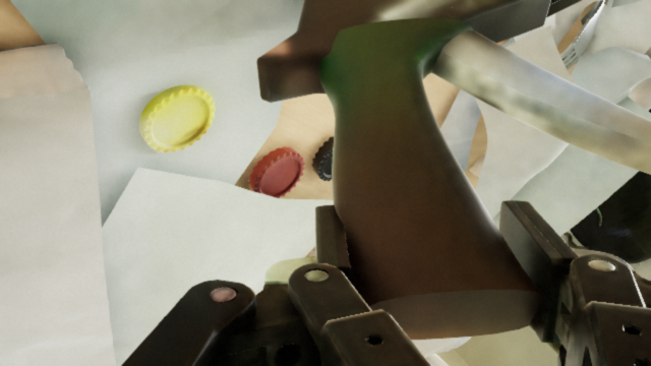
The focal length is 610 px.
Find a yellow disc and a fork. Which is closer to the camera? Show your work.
Yellow disc: pixel (176, 105), depth ≈ 24.1 cm
Fork: pixel (576, 47), depth ≈ 40.7 cm
Compare the depths: 24.1 < 40.7
Answer: yellow disc
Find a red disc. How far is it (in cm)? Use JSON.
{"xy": [275, 169], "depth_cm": 31.4}
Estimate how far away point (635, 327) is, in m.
0.10
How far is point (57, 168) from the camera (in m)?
0.20
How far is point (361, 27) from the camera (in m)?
0.21
